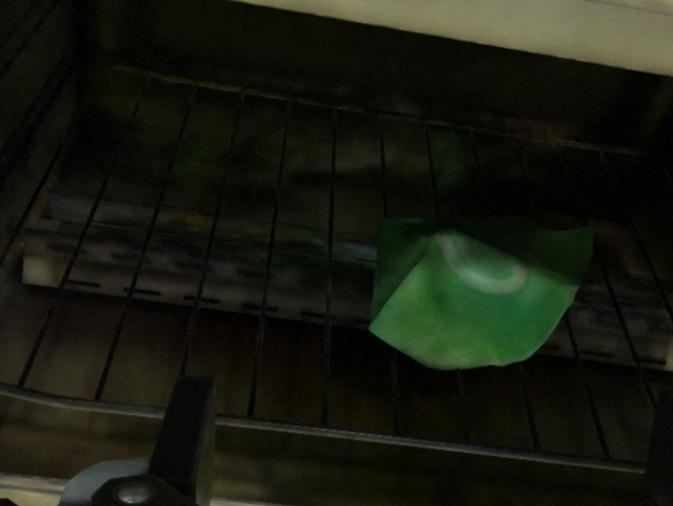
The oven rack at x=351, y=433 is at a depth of 22.0 centimeters.
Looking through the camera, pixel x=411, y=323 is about 24.2 centimeters away.
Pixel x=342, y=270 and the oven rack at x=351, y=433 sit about 9.5 centimeters from each other.
